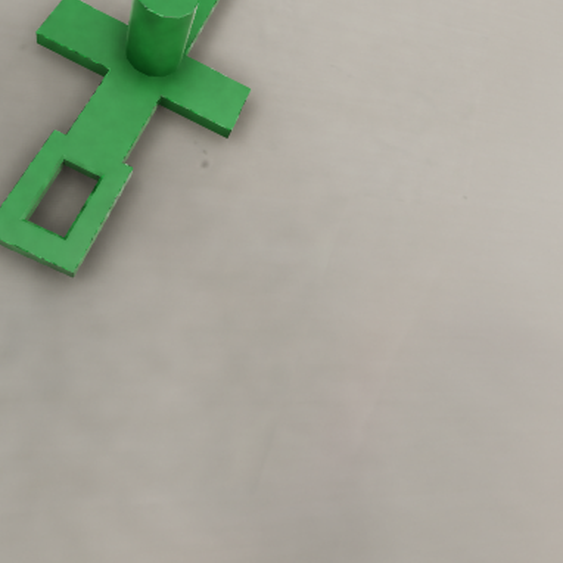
Query: From the camera, how far is the surface at (71, 227)?
[a] 0.151 m [b] 0.233 m [c] 0.360 m
Result: [a] 0.151 m
Query: Estimate the true distance between the surface at (411, 98) and the surface at (208, 358).
[a] 0.219 m [b] 0.148 m [c] 0.324 m [d] 0.100 m
Result: [b] 0.148 m
Query: Give me the range from the camera to the surface at (329, 540).
[a] 0.162 m [b] 0.286 m [c] 0.092 m
Result: [a] 0.162 m
Query: Can you tell how far the surface at (286, 413) is from the camera?
[a] 0.022 m [b] 0.085 m [c] 0.167 m [d] 0.043 m
Result: [c] 0.167 m
Query: From where the camera is, is the surface at (363, 282) the more distant one compared to the surface at (422, 61)?
[a] Yes [b] No
Result: [b] No
Query: From the camera's viewpoint, is the surface at (208, 358) closer in than the surface at (411, 98)?
[a] No [b] Yes
Result: [b] Yes
